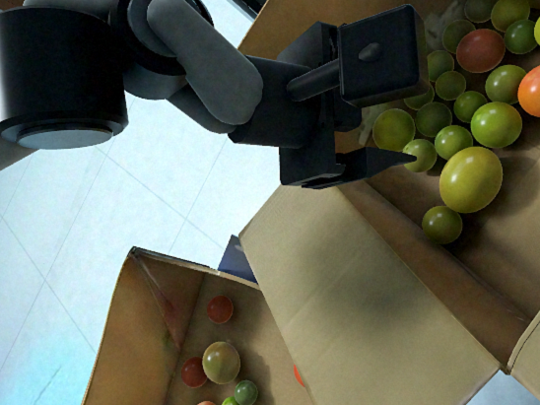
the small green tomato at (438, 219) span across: 37 mm
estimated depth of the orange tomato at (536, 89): 379 mm
